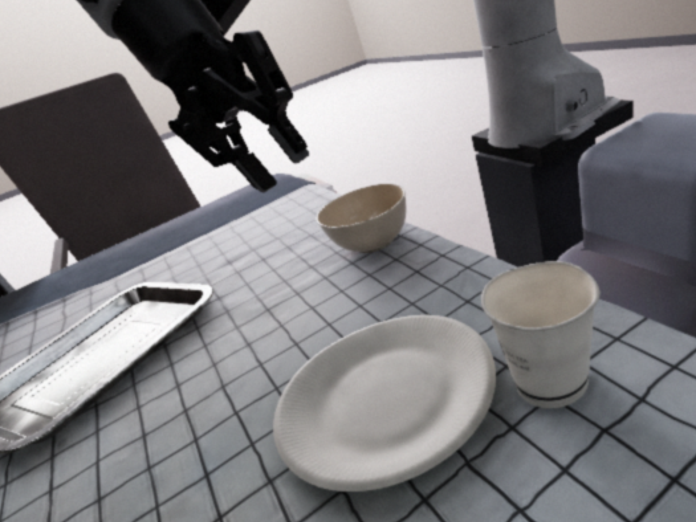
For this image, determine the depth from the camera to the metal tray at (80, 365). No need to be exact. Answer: The range from the camera to the metal tray at (80, 365) is 61 centimetres.
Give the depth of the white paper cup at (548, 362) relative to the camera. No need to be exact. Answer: The estimated depth of the white paper cup at (548, 362) from the camera is 27 centimetres.
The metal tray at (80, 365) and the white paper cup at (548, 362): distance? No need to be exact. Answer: The direct distance between the metal tray at (80, 365) and the white paper cup at (548, 362) works out to 55 centimetres.
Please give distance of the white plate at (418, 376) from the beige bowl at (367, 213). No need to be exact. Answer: Measured point to point, the white plate at (418, 376) and the beige bowl at (367, 213) are 33 centimetres apart.
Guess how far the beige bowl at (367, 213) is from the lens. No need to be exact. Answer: Relative to the camera, the beige bowl at (367, 213) sits at a depth of 65 centimetres.
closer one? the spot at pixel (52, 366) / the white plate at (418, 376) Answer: Comparing how far the spot at pixel (52, 366) and the white plate at (418, 376) are from the camera, the nearer is the white plate at (418, 376).
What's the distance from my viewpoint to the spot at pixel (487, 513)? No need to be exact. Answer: Along the camera's viewing axis, the spot at pixel (487, 513) is 25 centimetres out.
